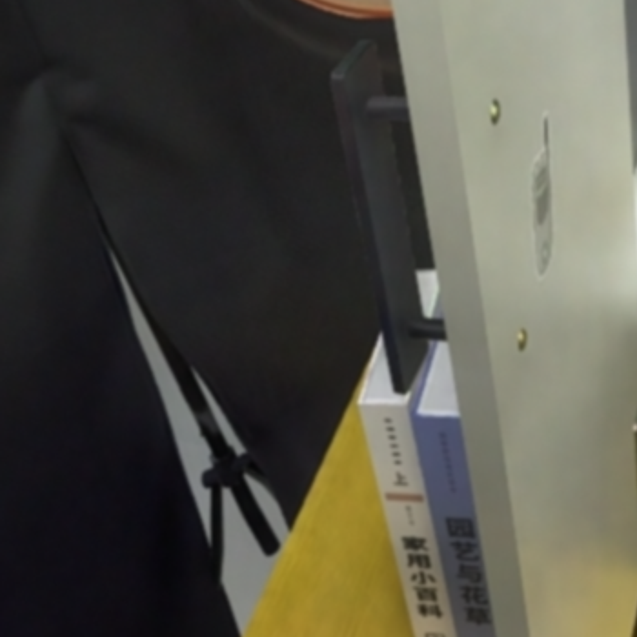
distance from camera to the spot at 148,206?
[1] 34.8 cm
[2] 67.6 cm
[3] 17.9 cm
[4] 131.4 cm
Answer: 4
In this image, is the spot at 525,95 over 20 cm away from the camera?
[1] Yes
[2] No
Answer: 1
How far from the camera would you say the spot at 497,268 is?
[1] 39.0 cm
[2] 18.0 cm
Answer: 1
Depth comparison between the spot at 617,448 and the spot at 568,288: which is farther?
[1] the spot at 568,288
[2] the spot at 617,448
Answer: 2
